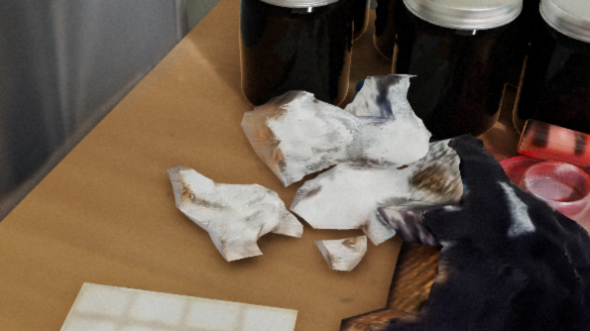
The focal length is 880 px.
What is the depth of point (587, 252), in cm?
47.5
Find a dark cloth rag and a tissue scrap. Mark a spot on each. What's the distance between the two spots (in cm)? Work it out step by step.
Dark cloth rag: pixel (519, 274), depth: about 43.3 cm
Tissue scrap: pixel (257, 215), depth: about 50.5 cm
Offset across the image: about 13.5 cm
Depth offset = 50.5 - 43.3 = 7.2 cm
Total distance = sqrt(offset across the image^2 + depth offset^2) = sqrt(13.5^2 + 7.2^2) = 15.3 cm
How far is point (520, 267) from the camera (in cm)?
43.9
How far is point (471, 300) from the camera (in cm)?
44.1
